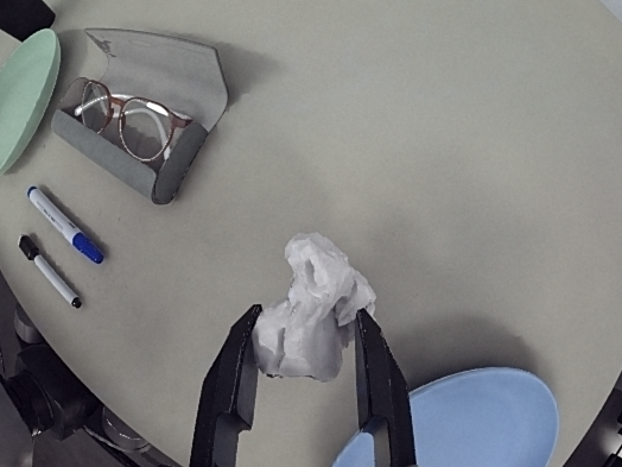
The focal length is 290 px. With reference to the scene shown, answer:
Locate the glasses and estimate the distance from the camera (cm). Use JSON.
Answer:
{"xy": [137, 115], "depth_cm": 17.1}

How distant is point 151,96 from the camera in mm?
195

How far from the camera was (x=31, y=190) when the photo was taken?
184 mm

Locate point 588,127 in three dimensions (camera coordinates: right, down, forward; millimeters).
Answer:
(268, -109, 179)

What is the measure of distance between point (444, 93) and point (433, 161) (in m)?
0.059

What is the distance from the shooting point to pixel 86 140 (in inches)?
6.54

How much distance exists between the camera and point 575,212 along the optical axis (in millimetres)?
174

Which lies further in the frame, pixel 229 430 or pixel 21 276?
pixel 21 276

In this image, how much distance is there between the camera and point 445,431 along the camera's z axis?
16.2cm

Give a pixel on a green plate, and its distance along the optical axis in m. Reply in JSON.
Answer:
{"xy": [27, 101], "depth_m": 0.204}

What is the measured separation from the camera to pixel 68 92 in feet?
0.573

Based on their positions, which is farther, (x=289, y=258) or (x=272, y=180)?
(x=272, y=180)

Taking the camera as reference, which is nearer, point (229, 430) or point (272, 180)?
point (229, 430)

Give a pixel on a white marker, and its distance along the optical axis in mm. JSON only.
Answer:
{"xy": [67, 228], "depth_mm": 179}

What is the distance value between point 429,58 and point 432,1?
0.261 feet

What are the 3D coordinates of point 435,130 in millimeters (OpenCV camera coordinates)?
(87, -74, 184)

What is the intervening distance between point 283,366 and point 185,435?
15.9 centimetres

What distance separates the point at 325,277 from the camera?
0.102 metres

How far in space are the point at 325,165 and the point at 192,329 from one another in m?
0.142

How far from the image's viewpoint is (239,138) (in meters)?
0.190
